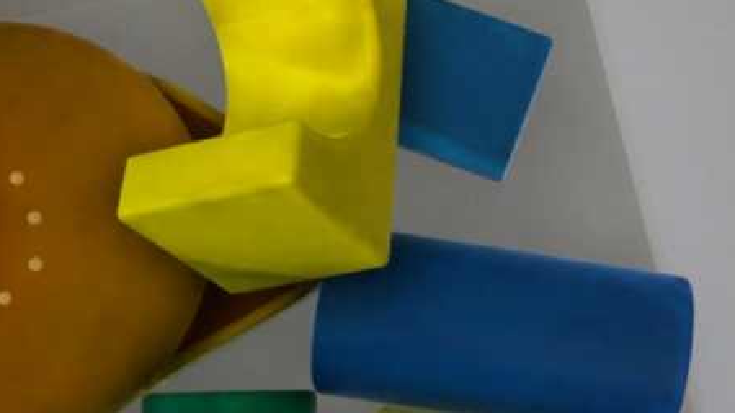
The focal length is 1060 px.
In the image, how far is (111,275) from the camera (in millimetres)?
178

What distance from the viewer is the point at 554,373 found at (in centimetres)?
16.7

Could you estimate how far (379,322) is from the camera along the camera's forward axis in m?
0.17

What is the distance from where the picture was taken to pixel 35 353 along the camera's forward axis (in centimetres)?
17.7

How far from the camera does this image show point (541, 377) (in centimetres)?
16.8

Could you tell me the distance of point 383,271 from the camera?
173 mm

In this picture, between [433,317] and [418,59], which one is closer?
[433,317]

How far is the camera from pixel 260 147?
0.494 ft

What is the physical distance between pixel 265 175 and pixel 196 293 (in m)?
0.05

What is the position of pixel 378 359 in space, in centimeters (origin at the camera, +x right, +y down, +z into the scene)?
(0.2, 2.5, 17.2)

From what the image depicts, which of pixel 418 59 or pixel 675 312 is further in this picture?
pixel 418 59

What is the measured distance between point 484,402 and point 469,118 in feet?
0.16

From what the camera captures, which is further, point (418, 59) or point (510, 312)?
point (418, 59)

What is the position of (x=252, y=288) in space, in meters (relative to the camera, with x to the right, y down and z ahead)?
(-0.018, 0.013, 0.177)

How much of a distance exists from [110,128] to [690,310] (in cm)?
9.9

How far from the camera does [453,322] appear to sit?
6.67 inches

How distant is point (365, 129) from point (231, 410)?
1.92 inches

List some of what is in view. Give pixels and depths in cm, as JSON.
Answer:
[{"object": "blue block", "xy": [539, 330], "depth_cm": 16.8}, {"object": "yellow block", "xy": [317, 214], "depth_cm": 15.3}]
